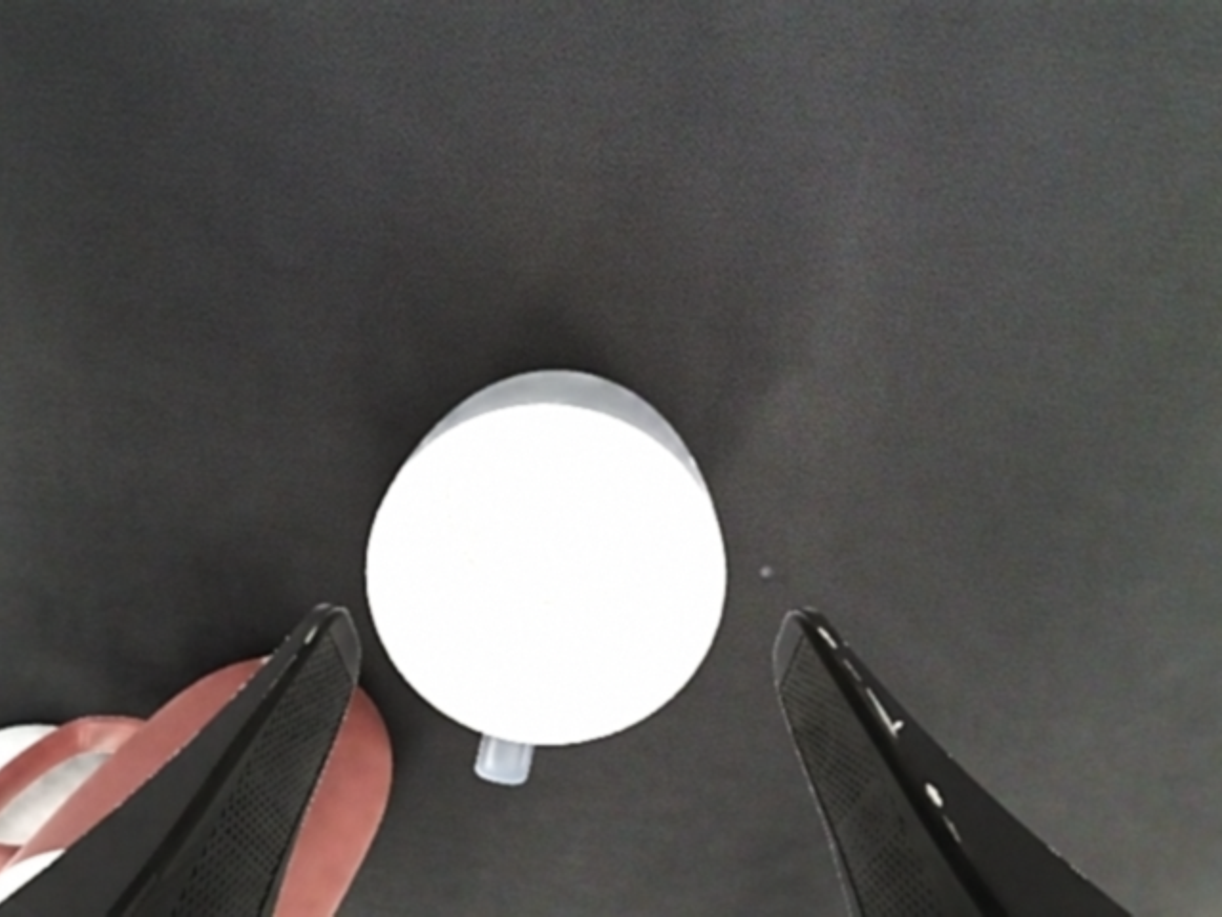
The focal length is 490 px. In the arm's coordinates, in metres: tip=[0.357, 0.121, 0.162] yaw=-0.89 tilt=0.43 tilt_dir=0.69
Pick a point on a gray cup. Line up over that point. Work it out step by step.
Gray cup: pixel (610, 597)
Where the gripper would land: (570, 534)
Error right in the image ≈ 0.015 m
Error up in the image ≈ -0.024 m
Image right, in the arm's axes = (cos(yaw), sin(yaw)) = (cos(-0.89), sin(-0.89)) = (0.629, -0.777)
Image up, in the arm's axes = (-sin(yaw), cos(yaw)) = (0.777, 0.629)
Move = error right × image right + error up × image up = 0.015 × (0.629, -0.777) + (-0.024) × (0.777, 0.629) = (-0.009, -0.027) m
New position = tip + move = (0.357, 0.121) + (-0.009, -0.027) = (0.348, 0.094) m
Distance to move = √((-0.009)² + (-0.027)²) = 0.028 m
Lined up before the move (within 0.02 m)? 0.028 ≥ 0.02, so no
